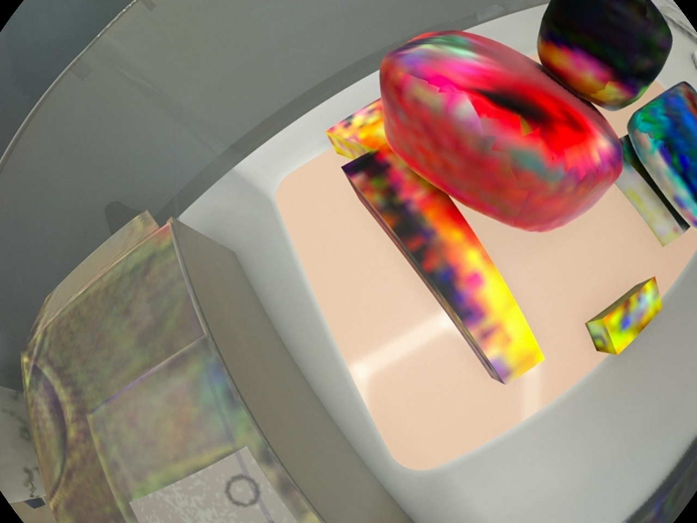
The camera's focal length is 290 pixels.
How far is the yellow block at (607, 331) from where the picture was taken?
A: 4 cm
B: 20 cm
C: 12 cm
D: 7 cm
Answer:
D
How far is the spot at pixel (367, 194) from where the picture was taken?
A: 47 cm
B: 102 cm
C: 10 cm
D: 21 cm
Answer:
C
How far is the spot at pixel (563, 38) from where the picture was taken?
A: 6 cm
B: 10 cm
Answer:
A
How far is the spot at pixel (588, 112) from where the picture was taken?
A: 13 cm
B: 23 cm
C: 7 cm
Answer:
C
